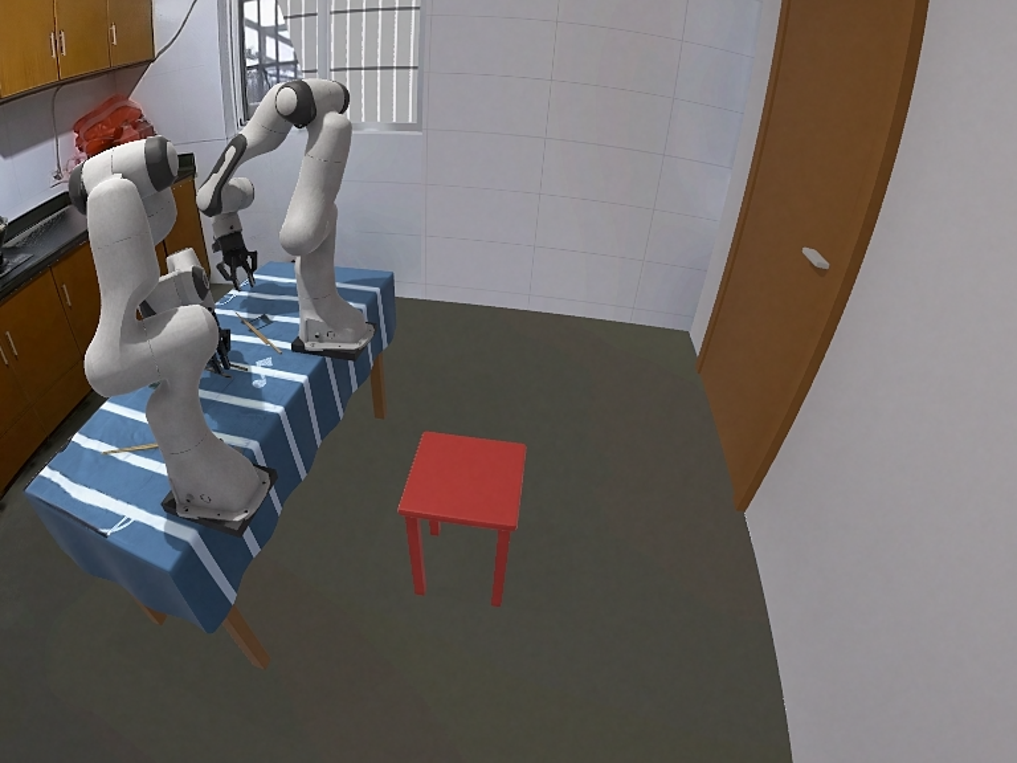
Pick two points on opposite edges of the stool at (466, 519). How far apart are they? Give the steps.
True size ≈ 29.6 cm
Endpoints: (398, 510), (517, 526)
Apparent size = √((517 - 398)² + (526 - 510)²) = 120 px
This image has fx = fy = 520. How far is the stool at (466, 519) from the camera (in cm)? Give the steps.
Distance = focal length · true size / apparent size = 520 · 29.6 / 120 = 128.3 cm
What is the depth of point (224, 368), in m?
1.278
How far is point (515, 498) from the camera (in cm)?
129.9
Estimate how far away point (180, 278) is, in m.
1.013
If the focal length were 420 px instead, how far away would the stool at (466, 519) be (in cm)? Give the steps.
Distance = focal length · true size / apparent size = 420 · 29.6 / 120 = 103.6 cm
